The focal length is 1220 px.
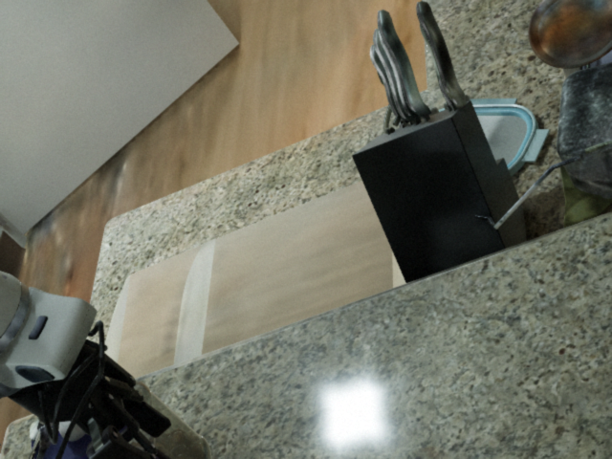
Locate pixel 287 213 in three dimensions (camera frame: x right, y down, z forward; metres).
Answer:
(-0.026, -0.022, 1.710)

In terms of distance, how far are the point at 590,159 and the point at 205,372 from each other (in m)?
0.516

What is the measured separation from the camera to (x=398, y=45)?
139.0 cm

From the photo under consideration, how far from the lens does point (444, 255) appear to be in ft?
4.589

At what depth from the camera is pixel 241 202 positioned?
1829 millimetres

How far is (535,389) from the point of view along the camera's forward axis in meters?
1.193

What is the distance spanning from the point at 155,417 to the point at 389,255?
0.509 m

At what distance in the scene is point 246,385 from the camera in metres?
1.406

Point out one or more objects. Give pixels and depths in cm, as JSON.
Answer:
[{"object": "knife", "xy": [449, 79], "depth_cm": 138.0}]

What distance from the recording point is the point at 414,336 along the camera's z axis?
1320 millimetres

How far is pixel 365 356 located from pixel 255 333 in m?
0.280

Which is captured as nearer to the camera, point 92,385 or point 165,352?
point 92,385

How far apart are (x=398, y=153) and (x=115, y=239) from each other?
2.283 feet

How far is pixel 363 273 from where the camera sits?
5.091 feet

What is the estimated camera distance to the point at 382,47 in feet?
4.712

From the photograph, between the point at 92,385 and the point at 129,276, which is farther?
the point at 129,276

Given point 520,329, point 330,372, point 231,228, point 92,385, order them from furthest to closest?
point 231,228, point 330,372, point 520,329, point 92,385

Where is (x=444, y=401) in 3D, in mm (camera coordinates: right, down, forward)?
(140, 174, 1243)
